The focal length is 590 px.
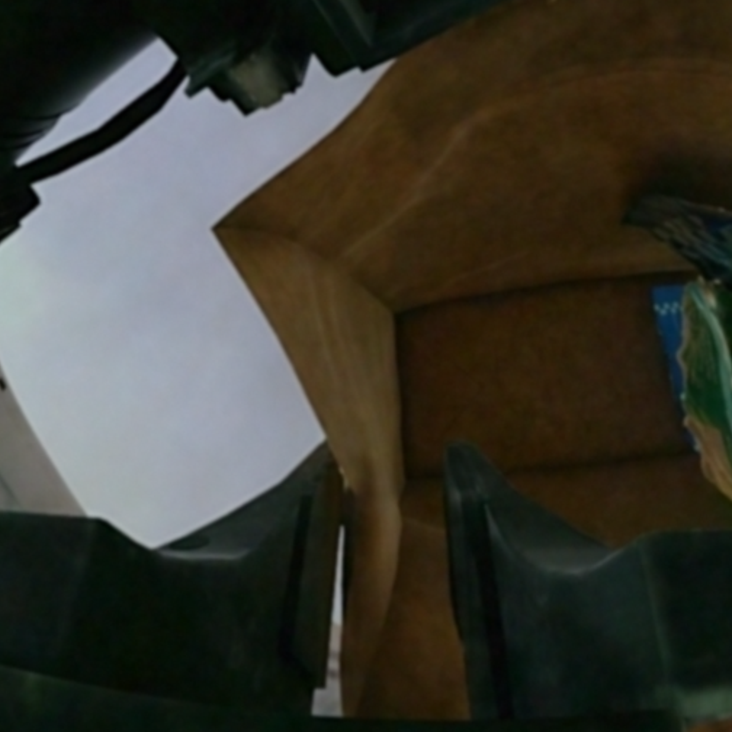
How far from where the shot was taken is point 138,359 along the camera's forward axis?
712 mm

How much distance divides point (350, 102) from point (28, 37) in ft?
2.079

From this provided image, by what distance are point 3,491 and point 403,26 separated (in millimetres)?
203

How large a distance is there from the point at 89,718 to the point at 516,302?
38.3 centimetres

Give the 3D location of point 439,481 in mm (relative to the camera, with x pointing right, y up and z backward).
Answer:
(50, -79, -393)

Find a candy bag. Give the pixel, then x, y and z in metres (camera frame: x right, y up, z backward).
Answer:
(700,352), at (0.148, 0.009, -0.231)

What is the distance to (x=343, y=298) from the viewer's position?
0.224m

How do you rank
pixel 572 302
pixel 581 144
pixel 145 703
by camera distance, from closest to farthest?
pixel 145 703 → pixel 581 144 → pixel 572 302

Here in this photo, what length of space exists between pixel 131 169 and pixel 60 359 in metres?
0.274

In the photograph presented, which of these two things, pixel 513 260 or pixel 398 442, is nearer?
pixel 513 260

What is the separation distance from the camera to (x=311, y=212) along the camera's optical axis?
0.458ft

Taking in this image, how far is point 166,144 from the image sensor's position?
0.714 meters

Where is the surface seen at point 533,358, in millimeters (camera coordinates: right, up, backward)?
(113, 7, -385)

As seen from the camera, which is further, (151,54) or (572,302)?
(151,54)

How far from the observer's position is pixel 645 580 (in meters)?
0.032

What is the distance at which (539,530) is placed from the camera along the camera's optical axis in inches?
3.28

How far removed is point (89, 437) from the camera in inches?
28.61

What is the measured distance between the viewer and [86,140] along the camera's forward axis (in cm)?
11.6
